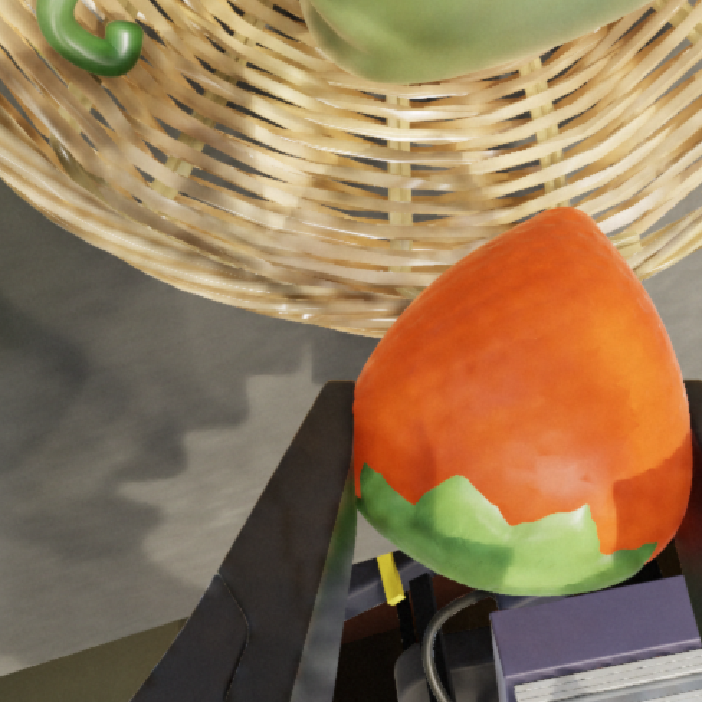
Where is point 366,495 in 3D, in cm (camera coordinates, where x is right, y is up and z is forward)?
(0.2, -1.8, 11.6)

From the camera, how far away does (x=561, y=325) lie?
10.8 cm

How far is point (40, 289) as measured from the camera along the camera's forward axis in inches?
8.91

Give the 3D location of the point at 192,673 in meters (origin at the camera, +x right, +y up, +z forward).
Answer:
(-0.014, -0.029, 0.089)

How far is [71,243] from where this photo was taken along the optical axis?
0.713ft

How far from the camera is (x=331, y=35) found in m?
0.111

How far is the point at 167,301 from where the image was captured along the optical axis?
9.18 inches

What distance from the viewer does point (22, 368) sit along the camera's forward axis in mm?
245

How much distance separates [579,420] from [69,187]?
3.18 inches

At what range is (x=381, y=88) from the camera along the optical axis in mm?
171

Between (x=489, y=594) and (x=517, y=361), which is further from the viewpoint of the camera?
(x=489, y=594)

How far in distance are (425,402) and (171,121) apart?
73 millimetres

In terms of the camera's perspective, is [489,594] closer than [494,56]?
No

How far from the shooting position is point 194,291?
153 millimetres

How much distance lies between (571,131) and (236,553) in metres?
0.104

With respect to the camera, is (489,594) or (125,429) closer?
(125,429)

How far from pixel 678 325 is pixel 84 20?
0.185 metres
